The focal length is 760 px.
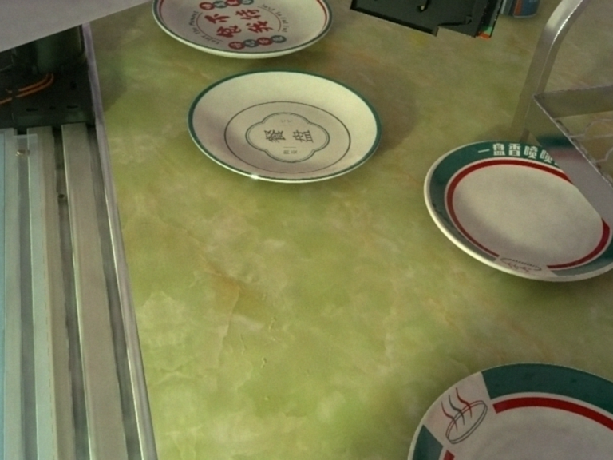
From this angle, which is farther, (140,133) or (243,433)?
(140,133)

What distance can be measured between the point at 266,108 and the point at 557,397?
394 millimetres

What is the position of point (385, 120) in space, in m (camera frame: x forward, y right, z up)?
(0.761, 0.079, 0.110)

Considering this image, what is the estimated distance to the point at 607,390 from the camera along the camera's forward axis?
1.656 feet

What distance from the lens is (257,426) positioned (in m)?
0.492

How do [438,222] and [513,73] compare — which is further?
[513,73]

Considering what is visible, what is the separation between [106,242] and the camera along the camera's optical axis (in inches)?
24.33

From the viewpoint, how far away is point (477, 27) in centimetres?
34.2

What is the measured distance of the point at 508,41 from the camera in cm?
90.4

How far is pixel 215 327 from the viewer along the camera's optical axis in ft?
1.803

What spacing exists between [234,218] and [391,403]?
0.699 feet

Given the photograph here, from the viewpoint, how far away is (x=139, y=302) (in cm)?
56.2

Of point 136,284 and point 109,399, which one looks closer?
point 109,399

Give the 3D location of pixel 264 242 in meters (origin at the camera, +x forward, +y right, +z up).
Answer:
(0.618, -0.034, -0.010)

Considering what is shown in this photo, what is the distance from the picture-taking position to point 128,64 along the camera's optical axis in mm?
800

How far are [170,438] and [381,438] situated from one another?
0.440 ft

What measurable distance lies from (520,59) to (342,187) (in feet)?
1.088

